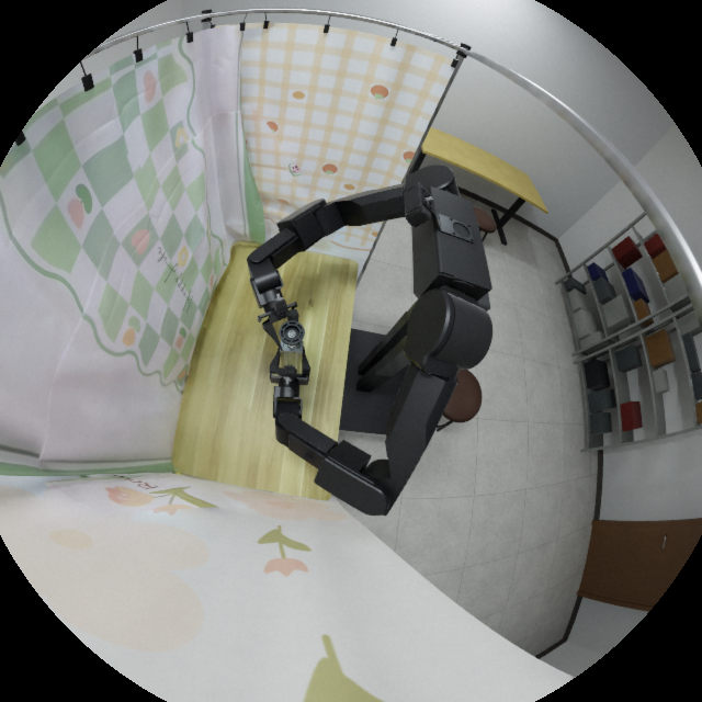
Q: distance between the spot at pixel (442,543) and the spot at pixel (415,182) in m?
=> 2.08 metres
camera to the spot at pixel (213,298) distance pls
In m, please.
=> 1.01 metres
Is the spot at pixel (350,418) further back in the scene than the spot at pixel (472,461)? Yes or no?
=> No
